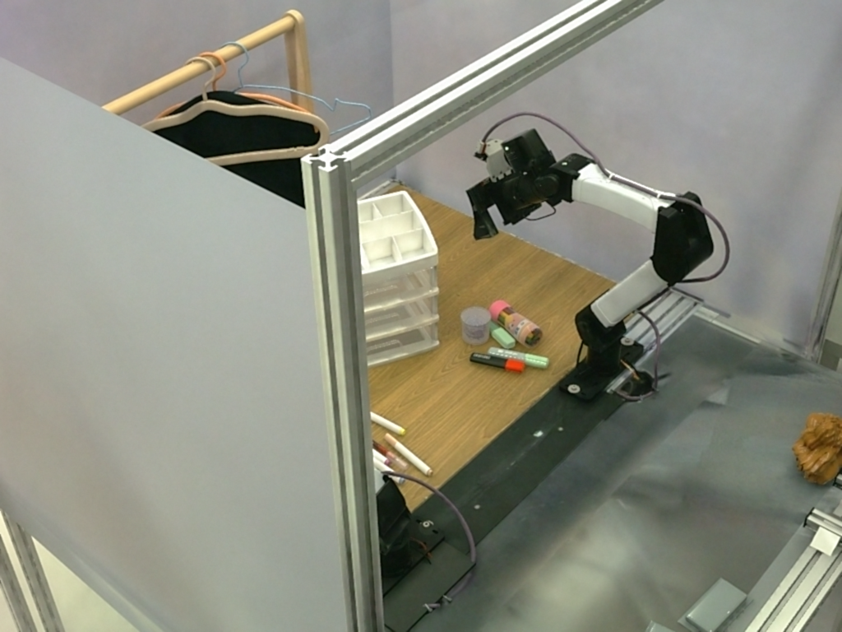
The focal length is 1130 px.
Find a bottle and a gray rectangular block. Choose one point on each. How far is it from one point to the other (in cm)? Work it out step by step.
Bottle: pixel (524, 331), depth ≈ 220.0 cm
Gray rectangular block: pixel (727, 610), depth ≈ 171.0 cm
Offset across the image ≈ 49.2 cm
Depth offset = 220.0 - 171.0 = 49.0 cm
Straight-line distance = √(offset across the image² + depth offset²) = √(49.2² + 49.0²) = 69.4 cm
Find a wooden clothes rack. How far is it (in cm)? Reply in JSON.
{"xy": [294, 30], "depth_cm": 211.7}
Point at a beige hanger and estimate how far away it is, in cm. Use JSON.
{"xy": [297, 113], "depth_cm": 202.6}
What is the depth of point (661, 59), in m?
2.102
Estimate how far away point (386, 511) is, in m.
1.713
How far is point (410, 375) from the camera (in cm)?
216.5
